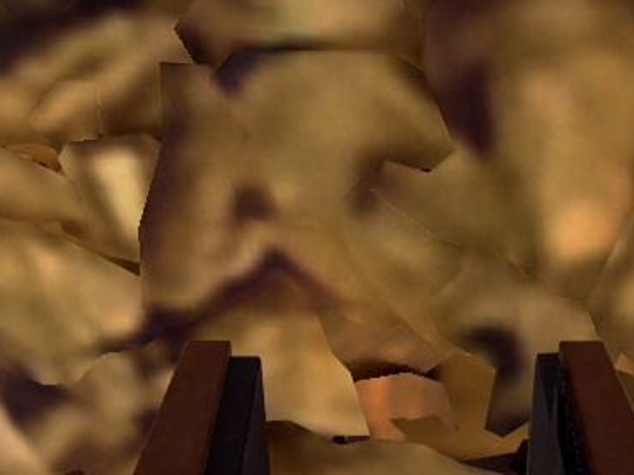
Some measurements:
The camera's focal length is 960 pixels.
Let me know the depth of the spot at (65,326). In inches, please. Return JSON.
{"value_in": 5.4}

Is the spot at (69,172) set back farther from the camera than the spot at (29,470)? Return JSON.
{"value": false}

What's the distance from my viewpoint to the spot at (493,402), in inches? Return JSON.
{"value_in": 4.8}

In the actual world, the spot at (69,172) is how far from the spot at (624,334), in inches? Return JSON.
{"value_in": 2.9}

Find which of the spot at (624,334) and the spot at (106,160) lies farther from the camera. Return JSON.
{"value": "spot at (106,160)"}

Say the depth of the spot at (411,188). In inches, please. Return JSON.
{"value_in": 4.2}

need distance the spot at (411,188) to the spot at (65,326)
In inches, please. Return JSON.
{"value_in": 2.3}

